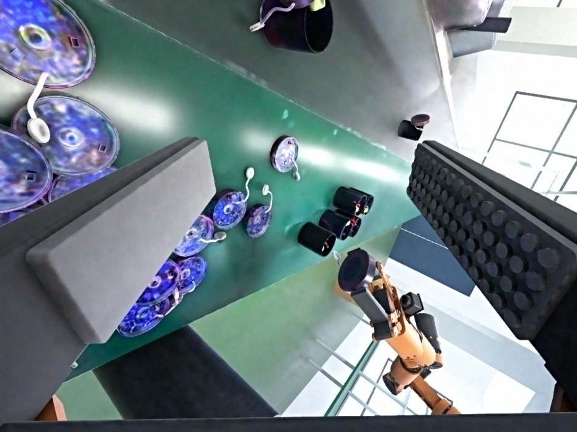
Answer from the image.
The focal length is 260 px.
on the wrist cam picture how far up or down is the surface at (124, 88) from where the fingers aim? Up 16 millimetres
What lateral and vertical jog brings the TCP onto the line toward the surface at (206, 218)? Left 145 millimetres, down 151 millimetres
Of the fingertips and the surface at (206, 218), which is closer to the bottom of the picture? The surface at (206, 218)
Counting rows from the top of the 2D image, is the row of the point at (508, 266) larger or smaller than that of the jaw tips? Larger
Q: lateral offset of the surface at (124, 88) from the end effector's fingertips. Left 166 millimetres
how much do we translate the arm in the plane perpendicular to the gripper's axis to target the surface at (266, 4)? Left 51 millimetres, up 98 millimetres
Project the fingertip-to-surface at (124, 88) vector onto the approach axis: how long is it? Around 158 millimetres
